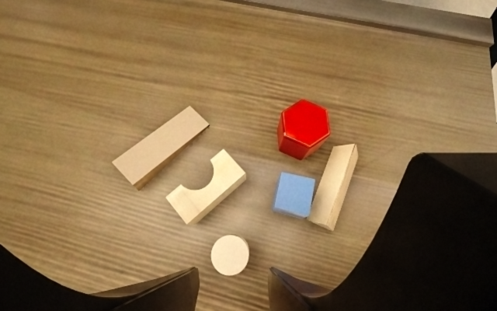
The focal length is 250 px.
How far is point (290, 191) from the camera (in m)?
0.202
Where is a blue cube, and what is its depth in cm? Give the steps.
Pixel: (290, 190)
Edge pixels: (289, 215), (298, 175)
Size in pixels = √((298 - 289)² + (215 - 175)²) = 41 px
Actual size ≈ 3.4 cm
Depth = focal length · actual size / size in pixels = 250 · 3.4 / 41 = 20.7 cm
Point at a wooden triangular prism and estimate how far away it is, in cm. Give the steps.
Pixel: (320, 212)
Edge pixels: (319, 225), (347, 144)
Size in pixels = √((347 - 319)² + (225 - 144)²) = 86 px
Actual size ≈ 7.6 cm
Depth = focal length · actual size / size in pixels = 250 · 7.6 / 86 = 22.1 cm
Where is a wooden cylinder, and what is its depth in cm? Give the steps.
Pixel: (228, 249)
Edge pixels: (211, 255), (249, 255)
Size in pixels = 249 - 211 = 38 px
Actual size ≈ 2.9 cm
Depth = focal length · actual size / size in pixels = 250 · 2.9 / 38 = 19.1 cm
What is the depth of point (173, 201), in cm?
20.2
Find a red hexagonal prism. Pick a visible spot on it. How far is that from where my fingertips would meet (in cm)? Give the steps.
Where the fingertips would meet: pixel (233, 275), depth ≈ 12.1 cm
Red hexagonal prism: pixel (303, 121), depth ≈ 20.8 cm
Ahead = object depth - fingertip depth = 20.8 - 12.1 = 8.7 cm
Right of the fingertips ≈ 5.2 cm
Down from the fingertips ≈ -8.5 cm
Total distance = √(ahead² + right² + down²) = √(8.7² + 5.2² + (-8.5)²) = 13.2 cm
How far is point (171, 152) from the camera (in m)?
0.231
